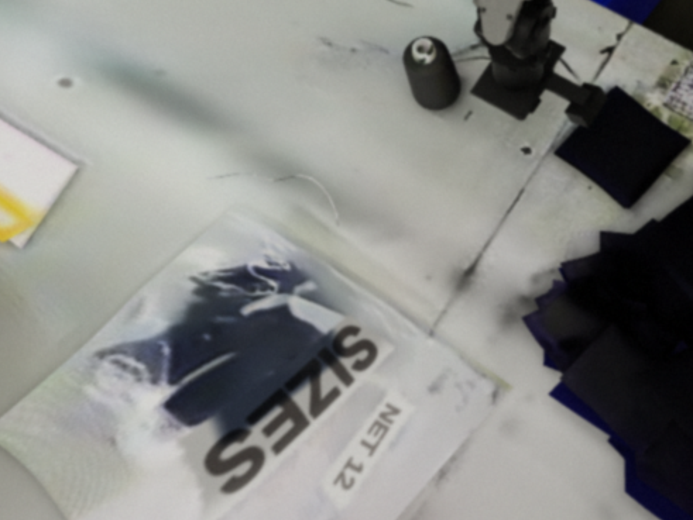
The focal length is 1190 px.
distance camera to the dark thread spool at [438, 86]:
4.7 ft
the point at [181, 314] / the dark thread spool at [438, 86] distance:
1.3 ft
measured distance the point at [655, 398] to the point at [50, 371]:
2.4 ft
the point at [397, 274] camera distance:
4.7 ft
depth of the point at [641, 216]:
4.6 ft
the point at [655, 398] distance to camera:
4.2 ft
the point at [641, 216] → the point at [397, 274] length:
1.0 ft
